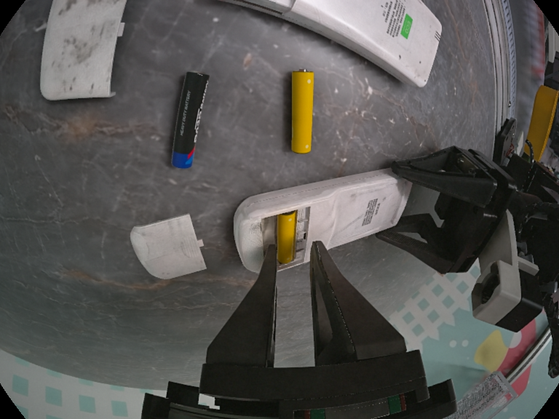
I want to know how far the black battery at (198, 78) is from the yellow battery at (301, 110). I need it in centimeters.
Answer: 4.9 cm.
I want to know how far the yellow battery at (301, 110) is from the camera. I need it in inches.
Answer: 3.9 in.
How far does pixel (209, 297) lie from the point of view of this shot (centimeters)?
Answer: 16.7 cm.
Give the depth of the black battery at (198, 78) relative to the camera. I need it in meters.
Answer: 0.074 m.
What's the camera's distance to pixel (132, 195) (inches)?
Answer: 3.9 in.
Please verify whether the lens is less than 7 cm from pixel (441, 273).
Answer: No.
